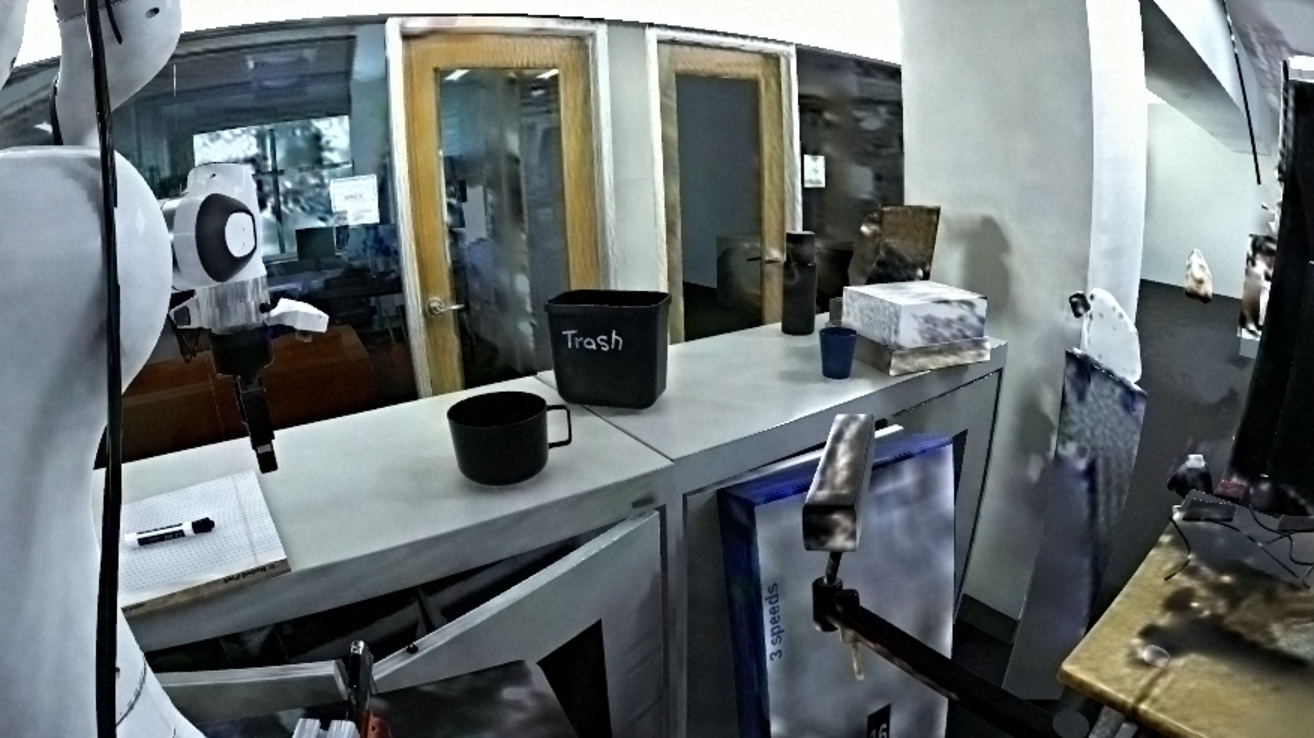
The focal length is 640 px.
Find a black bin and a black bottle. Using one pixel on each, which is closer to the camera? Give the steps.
Black bin: pixel (621, 372), depth ≈ 97.9 cm
Black bottle: pixel (797, 290), depth ≈ 135.4 cm
Compare the depths: 97.9 < 135.4
Closer to the camera: black bin
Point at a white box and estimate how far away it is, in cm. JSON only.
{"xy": [923, 315], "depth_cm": 108.5}
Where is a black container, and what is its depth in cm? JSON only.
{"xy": [497, 455], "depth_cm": 74.2}
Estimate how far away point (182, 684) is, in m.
0.48
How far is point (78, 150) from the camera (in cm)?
17.1
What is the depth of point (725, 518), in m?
0.87
